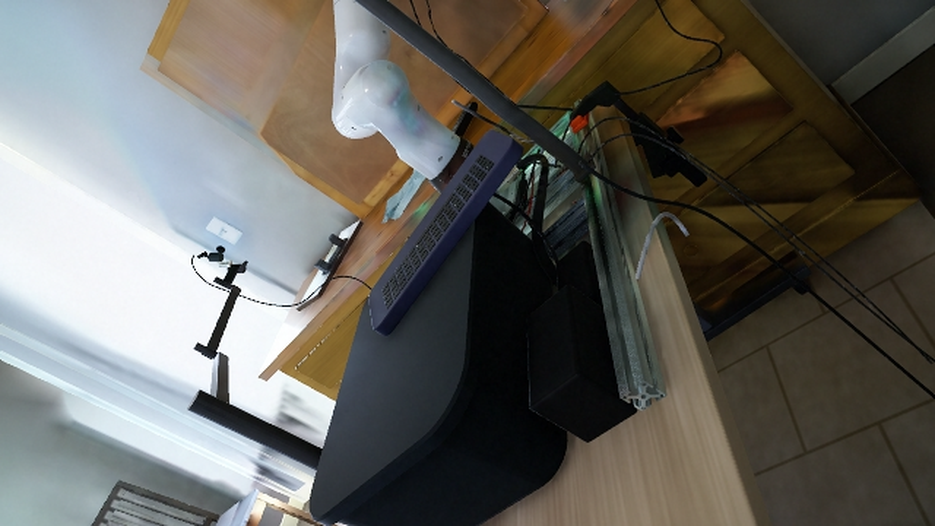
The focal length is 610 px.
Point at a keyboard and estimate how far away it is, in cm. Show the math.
Position in the image: (390, 288)
Edge pixels: (372, 324), (509, 135)
Size in the image = √((509 - 372)² + (324 - 135)²) = 233 px
Real size ≈ 36.7 cm
Distance from the camera = focal length × real size / size in the image = 610 × 36.7 / 233 = 96.1 cm
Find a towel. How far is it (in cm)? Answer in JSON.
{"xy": [399, 202], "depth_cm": 171.9}
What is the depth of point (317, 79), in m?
1.777
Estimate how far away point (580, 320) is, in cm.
75.3
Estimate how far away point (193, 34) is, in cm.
173.1
